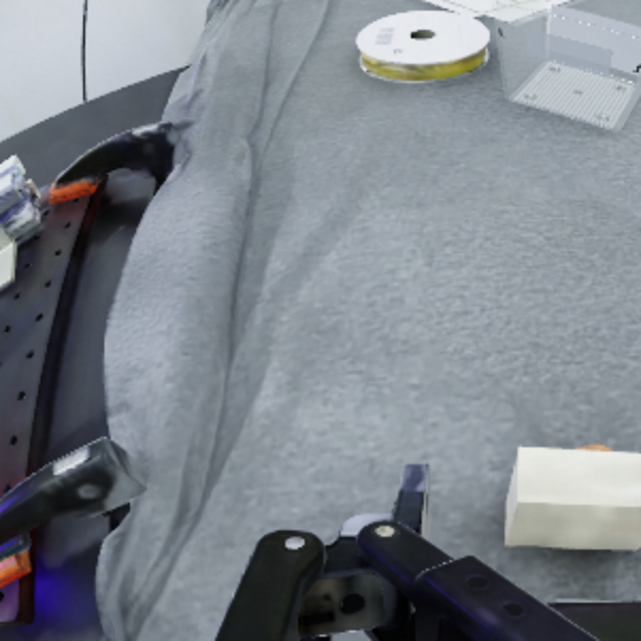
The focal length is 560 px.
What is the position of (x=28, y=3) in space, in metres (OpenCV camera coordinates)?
(-0.499, -0.535, 0.762)

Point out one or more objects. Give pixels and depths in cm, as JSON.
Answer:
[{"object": "ribbon spool", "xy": [395, 45], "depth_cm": 39.5}, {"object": "cream block", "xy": [597, 499], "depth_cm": 13.9}, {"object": "clear container", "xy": [571, 30], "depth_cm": 27.8}]

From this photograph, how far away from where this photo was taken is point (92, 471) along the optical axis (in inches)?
7.83

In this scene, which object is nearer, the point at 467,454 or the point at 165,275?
the point at 467,454

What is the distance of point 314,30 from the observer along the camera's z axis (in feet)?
1.583

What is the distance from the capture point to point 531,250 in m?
0.268

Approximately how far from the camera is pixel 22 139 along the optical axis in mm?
500

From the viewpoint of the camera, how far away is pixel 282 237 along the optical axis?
30.7 cm

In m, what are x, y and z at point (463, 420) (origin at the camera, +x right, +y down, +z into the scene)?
(0.057, 0.040, 0.218)

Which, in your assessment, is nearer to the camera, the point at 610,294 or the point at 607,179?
the point at 610,294

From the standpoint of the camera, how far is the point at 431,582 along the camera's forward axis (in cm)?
8.4

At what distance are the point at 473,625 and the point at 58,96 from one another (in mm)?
1079

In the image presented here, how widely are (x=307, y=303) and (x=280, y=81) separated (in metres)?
0.239

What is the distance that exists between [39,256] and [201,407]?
18.4 centimetres

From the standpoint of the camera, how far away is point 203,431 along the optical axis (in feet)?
0.782

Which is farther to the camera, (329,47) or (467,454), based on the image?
(329,47)

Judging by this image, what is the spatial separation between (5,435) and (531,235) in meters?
0.286

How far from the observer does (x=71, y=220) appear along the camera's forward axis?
0.354 metres
